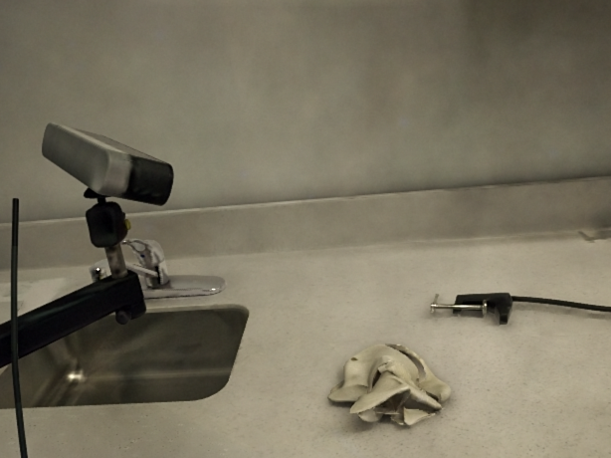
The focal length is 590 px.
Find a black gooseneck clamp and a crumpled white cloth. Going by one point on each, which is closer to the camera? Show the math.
Black gooseneck clamp: pixel (500, 309), depth ~ 88.2 cm
Crumpled white cloth: pixel (393, 379), depth ~ 70.6 cm
Compare the depths: 70.6 < 88.2
Closer: crumpled white cloth
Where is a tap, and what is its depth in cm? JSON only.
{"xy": [160, 271], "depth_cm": 106.8}
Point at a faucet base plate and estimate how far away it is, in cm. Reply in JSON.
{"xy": [177, 287], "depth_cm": 107.0}
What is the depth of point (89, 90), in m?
1.092
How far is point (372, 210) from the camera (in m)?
1.151
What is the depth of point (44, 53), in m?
1.066
